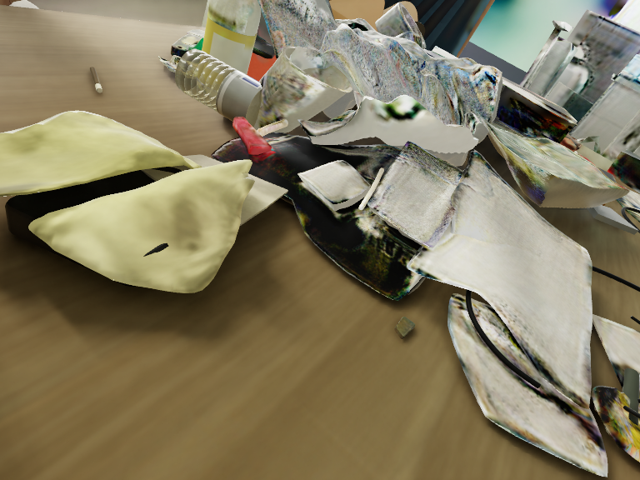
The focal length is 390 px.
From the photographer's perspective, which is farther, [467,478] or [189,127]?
[189,127]

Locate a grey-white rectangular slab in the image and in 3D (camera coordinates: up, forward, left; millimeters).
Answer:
[410, 202], at (42, 431, -101)

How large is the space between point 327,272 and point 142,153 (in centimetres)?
18.2

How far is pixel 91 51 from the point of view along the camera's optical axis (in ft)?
1.725

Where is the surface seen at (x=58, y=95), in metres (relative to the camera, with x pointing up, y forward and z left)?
(0.153, 0.420, 0.276)

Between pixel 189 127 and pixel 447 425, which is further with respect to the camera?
pixel 189 127

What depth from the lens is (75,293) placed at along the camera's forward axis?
256mm

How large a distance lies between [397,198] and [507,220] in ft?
0.523

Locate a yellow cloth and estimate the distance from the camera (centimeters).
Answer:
(187, 207), 29.2 centimeters

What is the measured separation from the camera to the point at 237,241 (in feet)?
1.140

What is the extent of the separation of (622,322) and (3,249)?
2.135ft

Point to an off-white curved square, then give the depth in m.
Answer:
(325, 181), 0.419 m

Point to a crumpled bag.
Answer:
(418,122)

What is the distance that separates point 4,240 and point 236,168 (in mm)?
166

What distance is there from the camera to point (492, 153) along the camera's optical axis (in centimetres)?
87.0

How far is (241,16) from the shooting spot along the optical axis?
1.614 ft

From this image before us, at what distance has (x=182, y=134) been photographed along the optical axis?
0.450 meters

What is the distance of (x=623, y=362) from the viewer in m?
0.412

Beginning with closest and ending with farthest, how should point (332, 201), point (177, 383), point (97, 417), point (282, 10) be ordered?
point (97, 417) → point (177, 383) → point (332, 201) → point (282, 10)

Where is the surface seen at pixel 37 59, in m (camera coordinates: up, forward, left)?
(0.208, 0.459, 0.326)

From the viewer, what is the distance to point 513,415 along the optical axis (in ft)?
0.985
